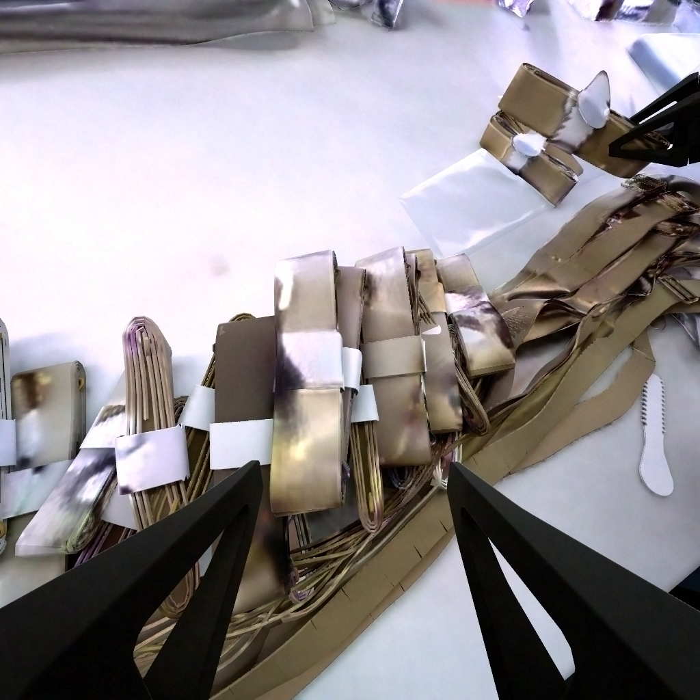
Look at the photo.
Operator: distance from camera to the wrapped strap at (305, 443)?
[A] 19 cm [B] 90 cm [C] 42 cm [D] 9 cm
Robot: [A] 19 cm
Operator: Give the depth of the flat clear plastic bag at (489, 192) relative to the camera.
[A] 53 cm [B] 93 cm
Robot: [A] 53 cm
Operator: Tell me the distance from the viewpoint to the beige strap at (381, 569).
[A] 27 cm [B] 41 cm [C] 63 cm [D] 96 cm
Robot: [A] 27 cm
